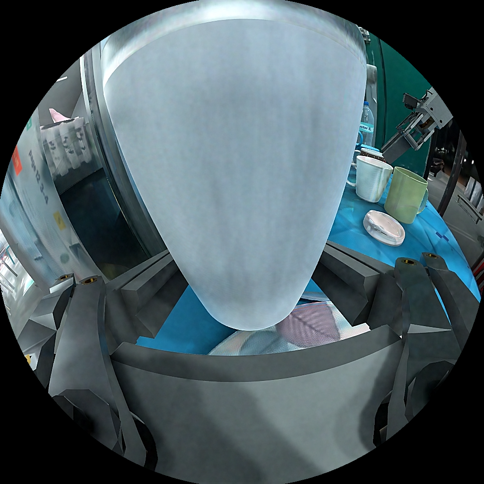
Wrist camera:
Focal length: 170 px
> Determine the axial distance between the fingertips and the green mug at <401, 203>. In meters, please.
0.119 meters or so.
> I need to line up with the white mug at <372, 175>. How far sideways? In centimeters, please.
Estimate: 25.4 centimeters right.
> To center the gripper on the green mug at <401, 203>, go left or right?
Right.
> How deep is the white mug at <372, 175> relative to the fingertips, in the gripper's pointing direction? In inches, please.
The white mug at <372, 175>: 6.5 inches.
